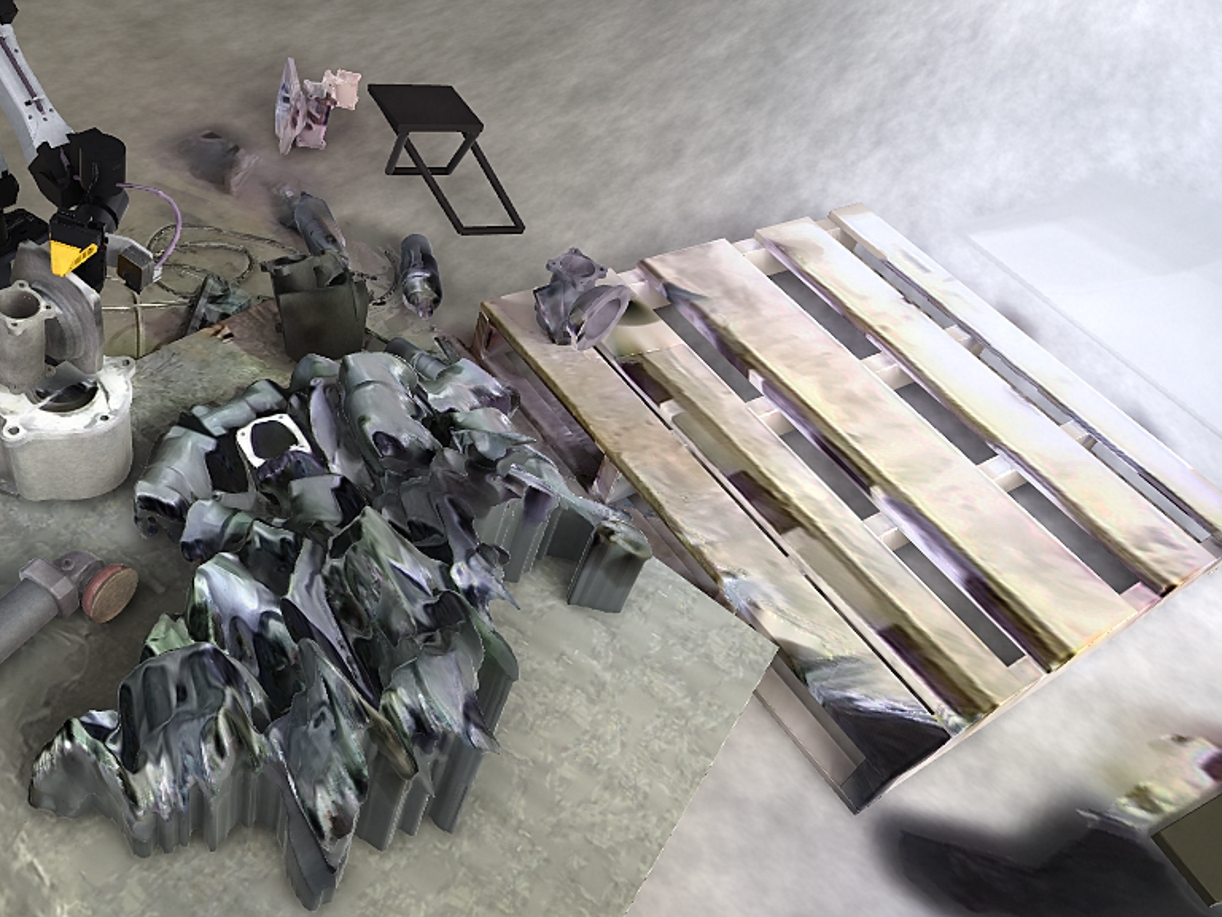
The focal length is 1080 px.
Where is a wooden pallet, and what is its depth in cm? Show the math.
Pixel: (1136, 529)
Endpoints: (705, 243), (1062, 673)
Size in pixels = √((1062 - 705)² + (673 - 243)²) = 559 px
Actual size ≈ 103.3 cm
Distance = focal length × actual size / size in pixels = 1080 × 103.3 / 559 = 199.6 cm
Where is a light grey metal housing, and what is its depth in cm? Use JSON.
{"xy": [89, 449], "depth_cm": 140.2}
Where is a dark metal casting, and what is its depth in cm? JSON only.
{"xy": [368, 742], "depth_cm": 108.1}
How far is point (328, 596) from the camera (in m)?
1.193
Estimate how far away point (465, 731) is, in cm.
110.5
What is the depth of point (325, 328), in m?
1.716
